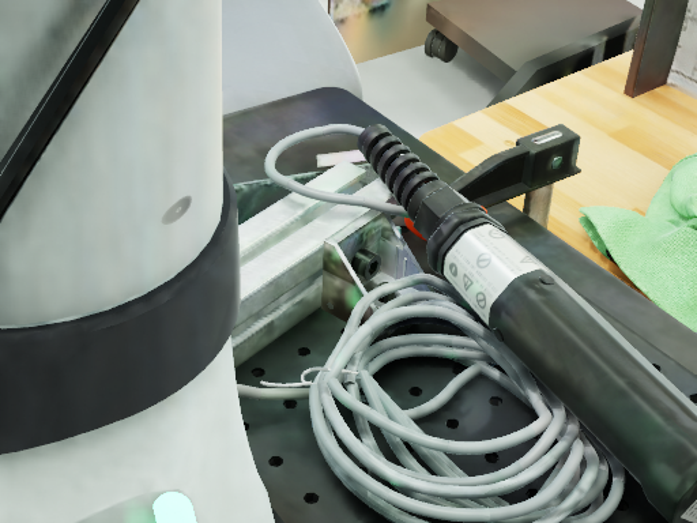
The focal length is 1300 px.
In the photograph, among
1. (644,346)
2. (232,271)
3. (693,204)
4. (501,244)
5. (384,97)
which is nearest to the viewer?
(232,271)

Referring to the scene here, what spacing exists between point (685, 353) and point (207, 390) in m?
0.33

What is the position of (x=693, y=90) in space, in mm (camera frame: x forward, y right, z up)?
(1110, 295, 146)

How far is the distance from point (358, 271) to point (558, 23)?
1.76 metres

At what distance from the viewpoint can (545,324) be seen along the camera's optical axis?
21.31 inches

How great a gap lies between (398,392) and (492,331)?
0.169ft

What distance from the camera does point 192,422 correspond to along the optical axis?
14.08 inches

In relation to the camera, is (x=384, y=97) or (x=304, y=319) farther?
(x=384, y=97)

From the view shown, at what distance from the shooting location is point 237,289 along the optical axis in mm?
367

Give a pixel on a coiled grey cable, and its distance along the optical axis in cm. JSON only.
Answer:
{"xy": [323, 132], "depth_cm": 66.7}

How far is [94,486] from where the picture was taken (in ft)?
1.12

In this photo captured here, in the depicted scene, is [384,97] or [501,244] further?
[384,97]

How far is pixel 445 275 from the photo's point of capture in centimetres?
59.1

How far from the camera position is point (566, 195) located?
98.6 centimetres

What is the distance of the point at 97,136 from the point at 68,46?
0.03 m

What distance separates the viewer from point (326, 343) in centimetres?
60.6

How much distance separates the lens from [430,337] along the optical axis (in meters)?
0.59

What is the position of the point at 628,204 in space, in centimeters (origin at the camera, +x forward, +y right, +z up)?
(97.8, 21.1, 4.3)
